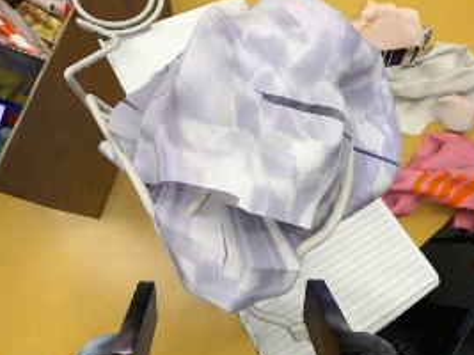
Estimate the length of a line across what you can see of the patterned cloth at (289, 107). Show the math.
Physical size ≈ 15.1 cm
Opposite edges: (160, 241), (360, 35)
Size in pixels = √((360 - 160)² + (241 - 35)²) = 287 px
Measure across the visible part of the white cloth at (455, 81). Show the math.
Physical size ≈ 15.6 cm
Opposite edges: (452, 130), (459, 44)
Size in pixels = √((459 - 452)² + (130 - 44)²) = 86 px
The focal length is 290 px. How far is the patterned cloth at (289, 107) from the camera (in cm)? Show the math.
Distance from the camera = focal length · physical size / size in pixels = 290 · 15.1 / 287 = 15.3 cm
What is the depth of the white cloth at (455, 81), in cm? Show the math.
Distance from the camera = focal length · physical size / size in pixels = 290 · 15.6 / 86 = 52.6 cm
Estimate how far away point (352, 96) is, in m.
0.187
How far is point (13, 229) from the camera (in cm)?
54.7
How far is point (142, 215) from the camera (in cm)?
54.4
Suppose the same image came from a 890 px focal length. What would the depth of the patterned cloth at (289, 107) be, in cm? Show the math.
Distance from the camera = focal length · physical size / size in pixels = 890 · 15.1 / 287 = 46.8 cm
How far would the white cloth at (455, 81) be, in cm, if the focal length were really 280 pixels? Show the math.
Distance from the camera = focal length · physical size / size in pixels = 280 · 15.6 / 86 = 50.8 cm
